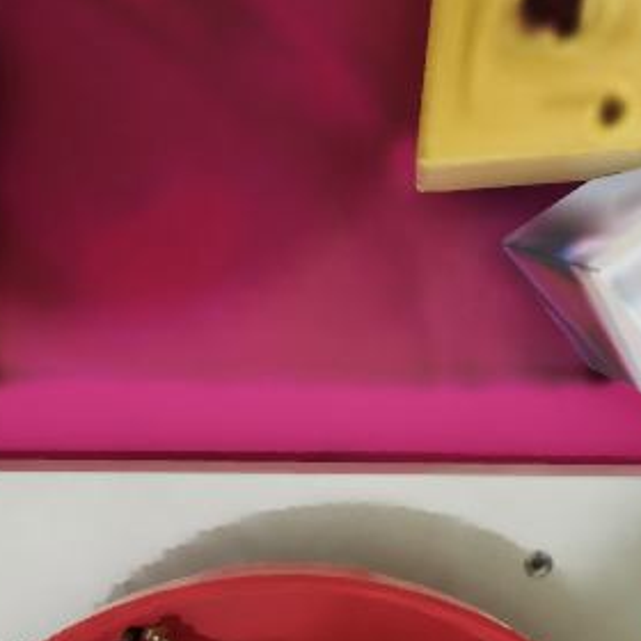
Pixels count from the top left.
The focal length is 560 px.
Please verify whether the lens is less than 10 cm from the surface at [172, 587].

yes

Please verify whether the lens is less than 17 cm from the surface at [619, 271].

yes

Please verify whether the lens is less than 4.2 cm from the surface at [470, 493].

no

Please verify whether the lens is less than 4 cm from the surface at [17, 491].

no

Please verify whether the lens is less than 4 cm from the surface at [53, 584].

no

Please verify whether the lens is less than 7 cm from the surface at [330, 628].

no

